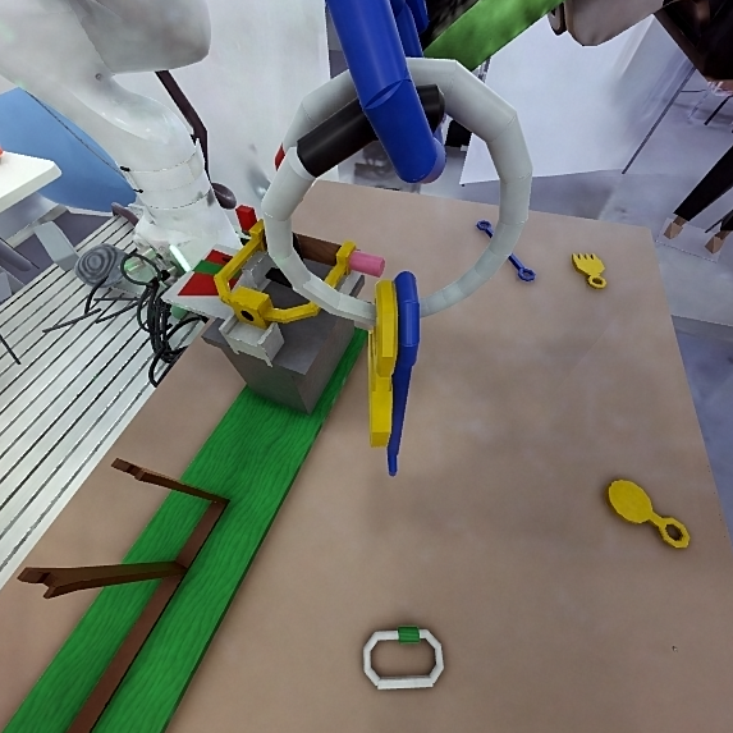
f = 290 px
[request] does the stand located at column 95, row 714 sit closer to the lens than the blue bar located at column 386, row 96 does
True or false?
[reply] False.
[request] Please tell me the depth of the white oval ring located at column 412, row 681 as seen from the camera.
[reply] 20.6 centimeters.
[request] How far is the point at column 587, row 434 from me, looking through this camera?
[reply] 30.9 centimeters.
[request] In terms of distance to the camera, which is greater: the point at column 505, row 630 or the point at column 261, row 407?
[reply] The point at column 261, row 407.
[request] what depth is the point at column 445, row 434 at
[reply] 31.1 centimeters.
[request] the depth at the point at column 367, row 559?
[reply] 25.1 centimeters.
